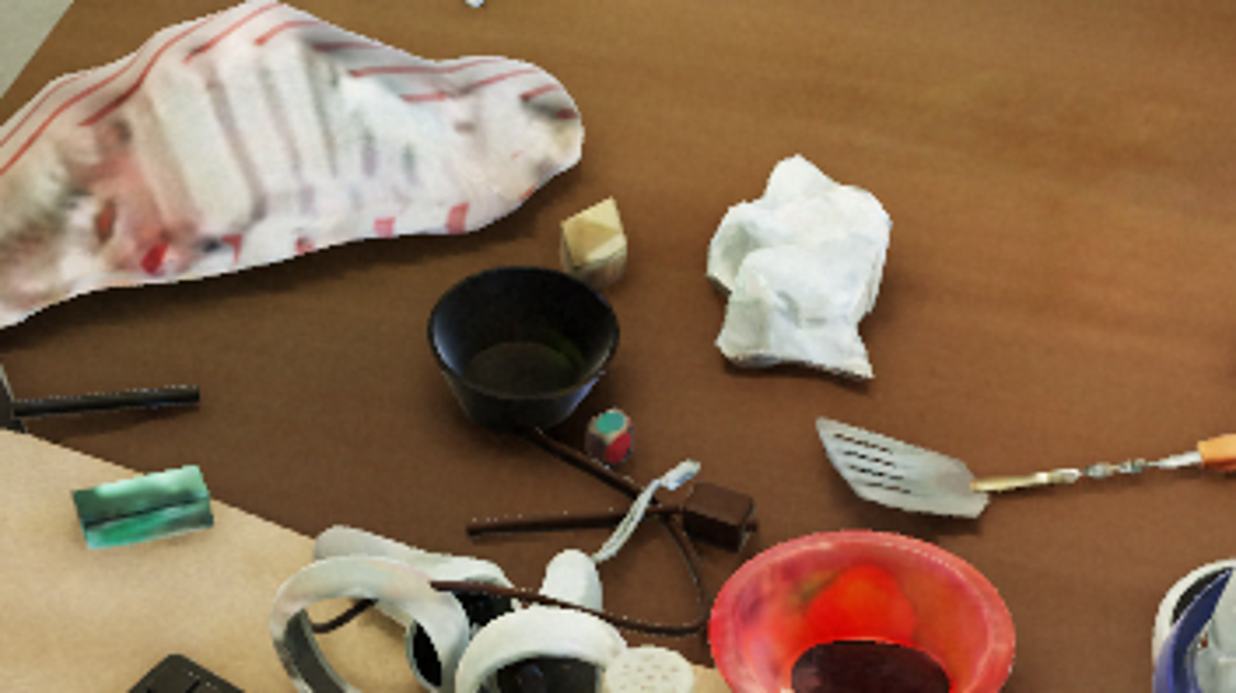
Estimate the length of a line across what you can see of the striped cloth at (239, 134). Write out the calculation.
Real span ≈ 14.4 cm
Edge pixels: (214, 14), (266, 262)
Apparent span = √((266 - 214)² + (262 - 14)²) = 253 px
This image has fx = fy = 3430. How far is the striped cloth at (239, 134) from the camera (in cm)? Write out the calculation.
Distance = focal length × real span / apparent span = 3430 × 14.4 / 253 = 195.2 cm
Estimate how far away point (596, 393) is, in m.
1.806
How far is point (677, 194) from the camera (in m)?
1.906
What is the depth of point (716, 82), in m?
1.968
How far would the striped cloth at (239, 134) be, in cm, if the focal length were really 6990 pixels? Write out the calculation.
Distance = focal length × real span / apparent span = 6990 × 14.4 / 253 = 397.8 cm
